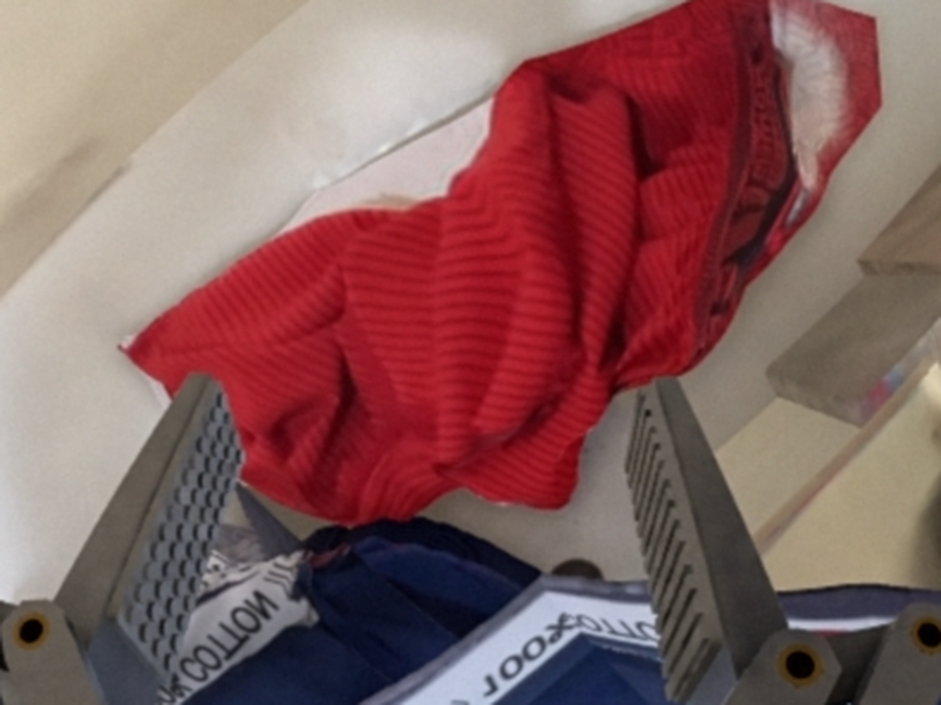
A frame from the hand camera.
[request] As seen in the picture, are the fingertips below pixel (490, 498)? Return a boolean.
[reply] False
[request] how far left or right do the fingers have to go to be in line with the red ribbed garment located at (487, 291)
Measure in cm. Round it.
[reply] 1cm to the right
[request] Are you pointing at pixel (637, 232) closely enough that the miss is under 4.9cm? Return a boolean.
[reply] False
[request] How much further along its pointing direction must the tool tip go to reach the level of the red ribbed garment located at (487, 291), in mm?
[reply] About 94mm
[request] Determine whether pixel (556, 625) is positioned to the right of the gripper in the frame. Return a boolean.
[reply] True
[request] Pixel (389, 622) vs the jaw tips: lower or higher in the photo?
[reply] Lower
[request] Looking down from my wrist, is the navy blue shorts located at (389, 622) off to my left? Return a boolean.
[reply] True
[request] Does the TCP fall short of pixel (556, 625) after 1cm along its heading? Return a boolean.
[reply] True
